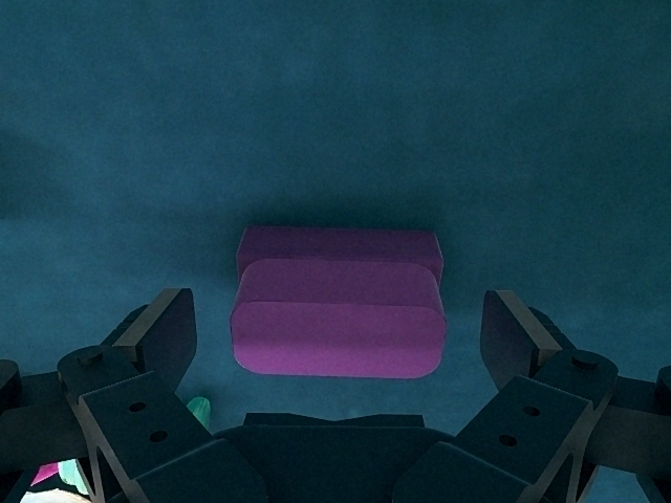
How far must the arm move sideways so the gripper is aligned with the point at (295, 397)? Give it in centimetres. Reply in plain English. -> Measured sideways from the fingers, the position of the point at (295, 397) is 1.9 cm left.
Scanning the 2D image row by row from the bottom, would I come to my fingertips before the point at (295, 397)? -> No.
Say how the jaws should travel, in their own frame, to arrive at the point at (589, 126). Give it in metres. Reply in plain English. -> The TCP reaches the point at (589, 126) after a tool-frame translation of 0.075 m right, 0.054 m up and 0.014 m forward.
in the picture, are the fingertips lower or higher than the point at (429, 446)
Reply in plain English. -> In the picture, the fingertips appear higher than the point at (429, 446).
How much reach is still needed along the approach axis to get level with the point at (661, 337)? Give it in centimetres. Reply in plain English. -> Only counting the approach direction, the point at (661, 337) is forward of the fingertip plane by 3.6 cm.
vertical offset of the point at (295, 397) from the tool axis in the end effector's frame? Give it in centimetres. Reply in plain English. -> For the arm to point straight at the point at (295, 397), its up/down shift in the end effector's frame is 6.2 cm down.
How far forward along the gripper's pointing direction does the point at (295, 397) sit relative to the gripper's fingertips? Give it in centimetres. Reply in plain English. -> Measured along the approach axis, the fingertips are short of the point at (295, 397) by 4.5 cm.
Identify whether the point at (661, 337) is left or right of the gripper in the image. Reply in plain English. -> The point at (661, 337) lies to the gripper's right.
